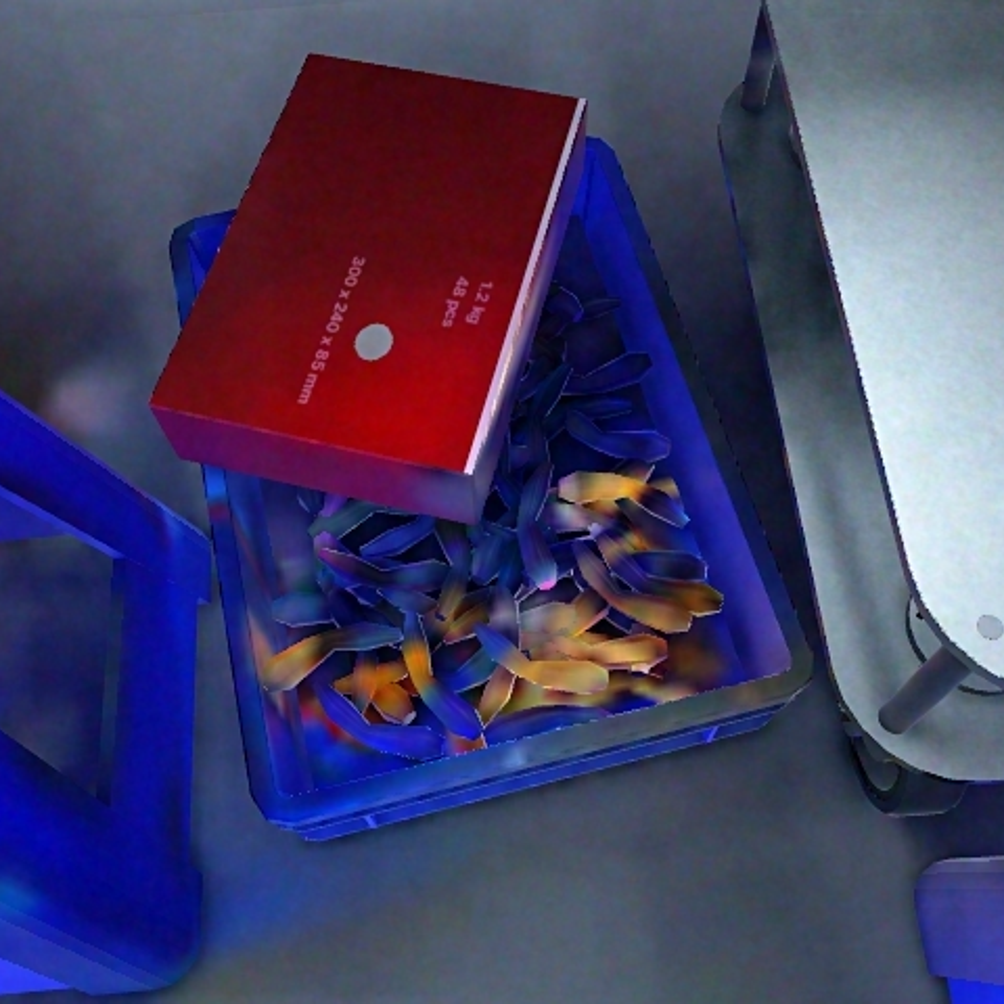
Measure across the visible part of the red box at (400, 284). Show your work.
Physical size ≈ 26.3 cm
Edge pixels: (226, 233), (537, 324)
Apparent size = √((537 - 226)² + (324 - 233)²) = 324 px
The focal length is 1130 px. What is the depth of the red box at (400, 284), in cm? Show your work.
Depth = focal length × physical size / apparent size = 1130 × 26.3 / 324 = 91.7 cm
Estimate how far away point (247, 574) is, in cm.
89.9
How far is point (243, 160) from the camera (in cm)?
124.4
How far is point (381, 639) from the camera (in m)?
0.869
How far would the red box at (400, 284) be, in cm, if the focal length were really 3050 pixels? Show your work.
Depth = focal length × physical size / apparent size = 3050 × 26.3 / 324 = 247.6 cm
